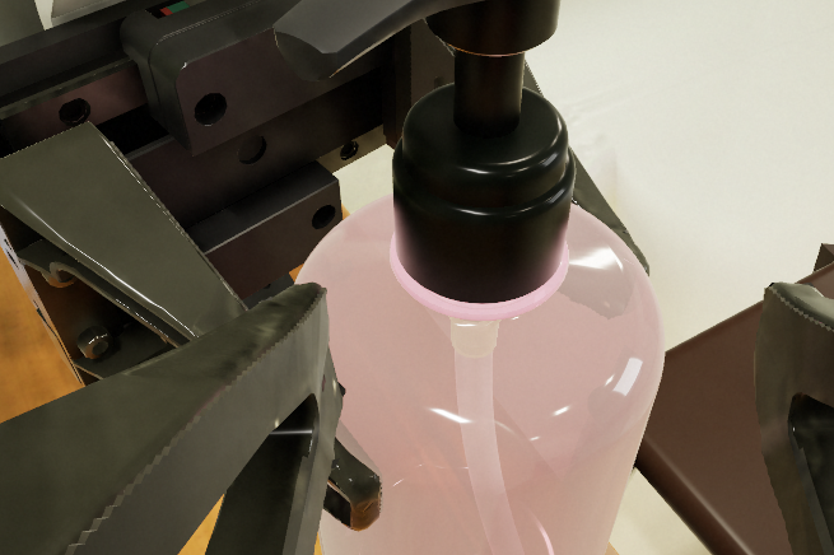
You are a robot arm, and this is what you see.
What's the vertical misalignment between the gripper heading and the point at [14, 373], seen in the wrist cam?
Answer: 21.8 centimetres down.
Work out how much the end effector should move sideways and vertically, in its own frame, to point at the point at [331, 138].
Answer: 4.1 centimetres left, then 1.7 centimetres down.
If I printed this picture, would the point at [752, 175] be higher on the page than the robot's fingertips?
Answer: Yes.
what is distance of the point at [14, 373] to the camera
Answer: 44.5 centimetres.
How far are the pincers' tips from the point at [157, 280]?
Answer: 6.3 centimetres.
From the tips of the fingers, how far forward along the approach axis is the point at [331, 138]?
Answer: 10.2 centimetres.
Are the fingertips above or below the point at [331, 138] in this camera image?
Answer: Below.
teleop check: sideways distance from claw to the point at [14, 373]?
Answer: 24.6 centimetres left.
